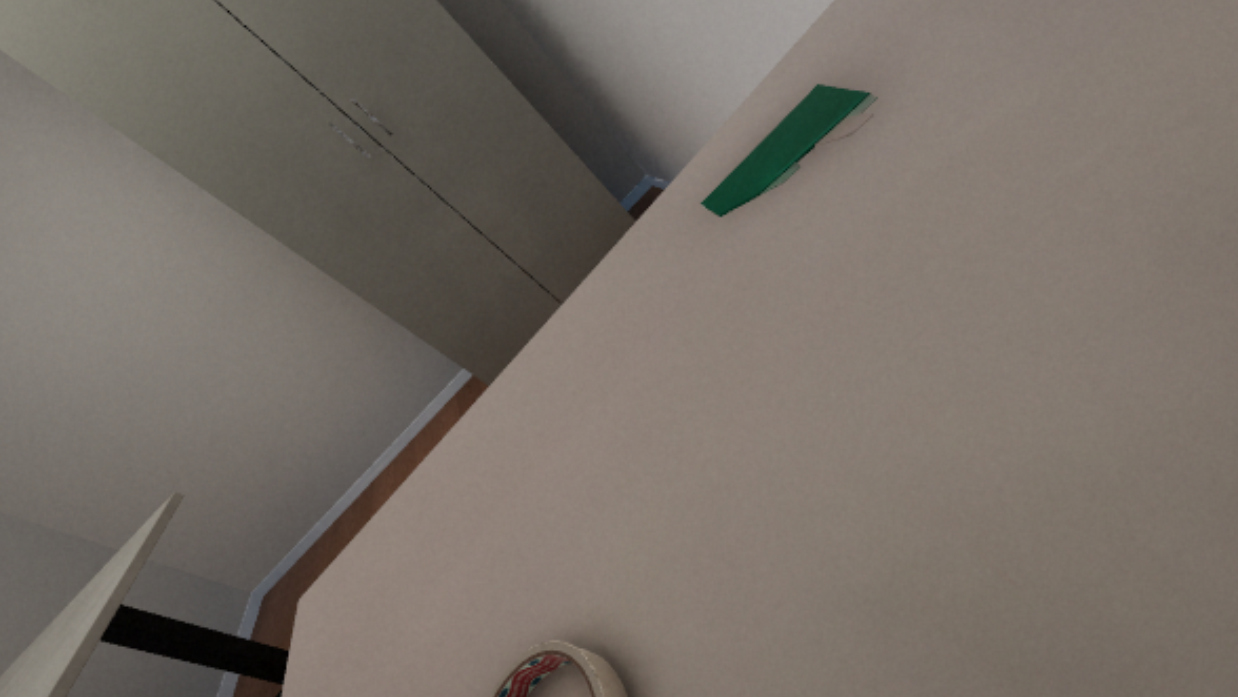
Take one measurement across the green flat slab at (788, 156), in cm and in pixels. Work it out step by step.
Actual span: about 13.2 cm
Edge pixels: (737, 208), (854, 90)
Span in the image = sqrt((854 - 737)^2 + (208 - 90)^2) = 166 px
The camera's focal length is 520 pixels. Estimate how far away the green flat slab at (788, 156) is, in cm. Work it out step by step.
Distance from the camera = focal length * actual span / span in the image = 520 * 13.2 / 166 = 41.3 cm
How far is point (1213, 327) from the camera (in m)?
0.178
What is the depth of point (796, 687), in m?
0.193
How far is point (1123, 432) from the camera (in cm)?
17.7
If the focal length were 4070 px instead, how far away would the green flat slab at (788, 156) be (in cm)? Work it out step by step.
Distance from the camera = focal length * actual span / span in the image = 4070 * 13.2 / 166 = 323.6 cm
